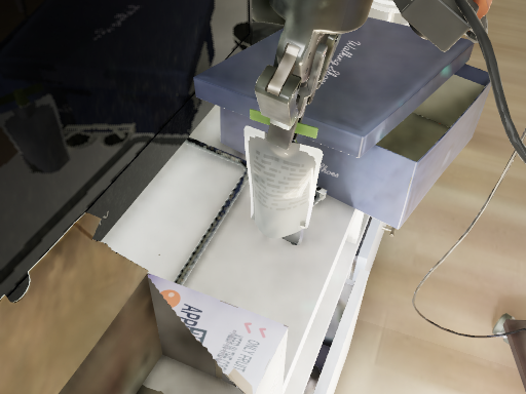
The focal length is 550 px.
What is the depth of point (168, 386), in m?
0.56
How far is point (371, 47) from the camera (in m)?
0.82
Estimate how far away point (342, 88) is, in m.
0.73
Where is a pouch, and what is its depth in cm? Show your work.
Location: (285, 215)
Edge pixels: (248, 179), (314, 193)
Size in pixels = √((314 - 248)² + (193 - 179)²) = 67 px
Physical size ≈ 6.5 cm
Depth = focal length × physical size / size in pixels = 550 × 6.5 / 67 = 53.4 cm
